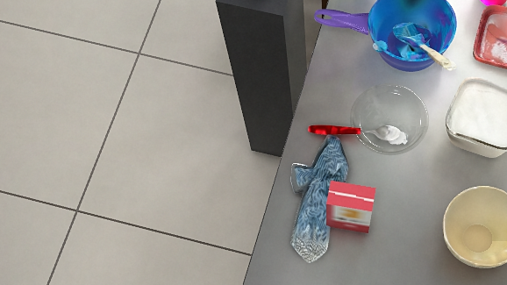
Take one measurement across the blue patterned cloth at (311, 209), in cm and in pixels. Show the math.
Physical size ≈ 23.3 cm
Edges: (302, 257), (326, 135)
Size in pixels = sqrt((326 - 302)^2 + (257 - 135)^2) = 124 px
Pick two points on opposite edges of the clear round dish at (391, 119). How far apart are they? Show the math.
Physical size ≈ 14.6 cm
Edges: (350, 119), (428, 119)
Size in pixels = 428 - 350 = 78 px
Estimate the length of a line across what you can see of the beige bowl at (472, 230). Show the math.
Physical size ≈ 14.0 cm
Edges: (466, 189), (503, 263)
Size in pixels = sqrt((503 - 466)^2 + (263 - 189)^2) = 83 px
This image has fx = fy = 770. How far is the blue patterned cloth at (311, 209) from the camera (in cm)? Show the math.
Distance from the camera = focal length * physical size / size in pixels = 770 * 23.3 / 124 = 144.7 cm
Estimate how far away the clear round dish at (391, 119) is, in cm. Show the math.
Distance from the camera = focal length * physical size / size in pixels = 770 * 14.6 / 78 = 144.1 cm
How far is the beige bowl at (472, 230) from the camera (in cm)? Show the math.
Distance from the camera = focal length * physical size / size in pixels = 770 * 14.0 / 83 = 129.9 cm
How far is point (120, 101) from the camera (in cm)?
230.9
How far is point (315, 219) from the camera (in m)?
1.36
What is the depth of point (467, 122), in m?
1.37
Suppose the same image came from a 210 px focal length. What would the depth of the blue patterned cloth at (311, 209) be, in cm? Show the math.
Distance from the camera = focal length * physical size / size in pixels = 210 * 23.3 / 124 = 39.5 cm
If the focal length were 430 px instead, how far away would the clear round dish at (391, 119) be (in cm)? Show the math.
Distance from the camera = focal length * physical size / size in pixels = 430 * 14.6 / 78 = 80.5 cm
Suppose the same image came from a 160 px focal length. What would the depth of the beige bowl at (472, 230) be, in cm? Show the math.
Distance from the camera = focal length * physical size / size in pixels = 160 * 14.0 / 83 = 27.0 cm
